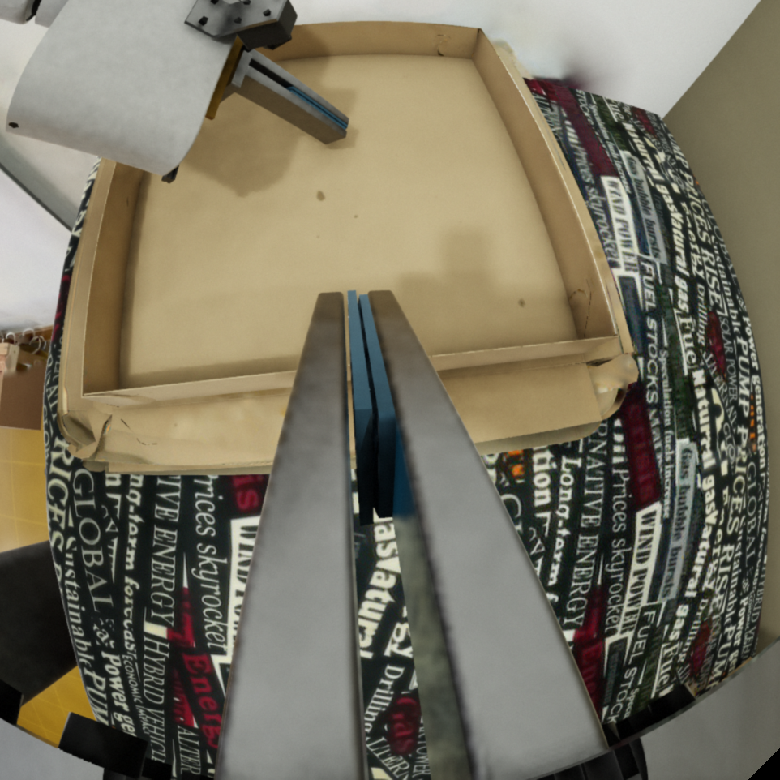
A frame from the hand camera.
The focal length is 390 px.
What is the separation between the fingertips and point 413,41? No need to be exact. Tell me briefly.
The distance separating point 413,41 from the fingertips is 35 centimeters.
What is the separation between the fingertips and point 139,589? No need to be exact. Tell me briefly.
The distance separating point 139,589 from the fingertips is 29 centimeters.
What is the separation between the fingertips and point 267,186? No need to be exact. Tell me briefly.
The distance separating point 267,186 from the fingertips is 20 centimeters.
